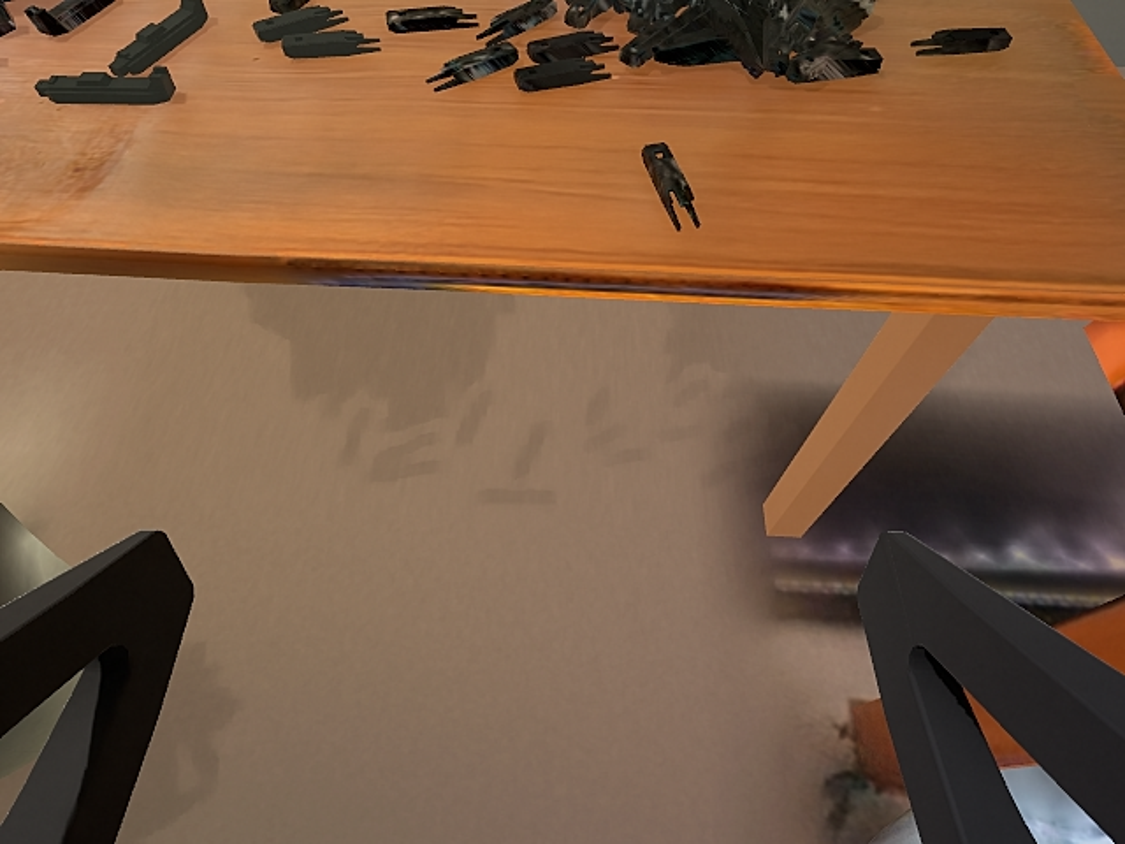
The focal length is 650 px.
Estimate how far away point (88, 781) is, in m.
0.077
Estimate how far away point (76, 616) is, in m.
0.074
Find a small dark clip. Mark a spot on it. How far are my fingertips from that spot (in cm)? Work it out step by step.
Where the fingertips would meet: pixel (524, 560), depth ≈ 9.4 cm
Small dark clip: pixel (487, 65), depth ≈ 38.7 cm
Forward = object depth − fingertip depth = 38.7 − 9.4 = 29.3 cm
Right of the fingertips ≈ -3.9 cm
Down from the fingertips ≈ -23.2 cm
Distance = √(forward² + right² + down²) = √(29.3² + (-3.9)² + (-23.2)²) = 37.6 cm
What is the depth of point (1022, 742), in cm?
6.4
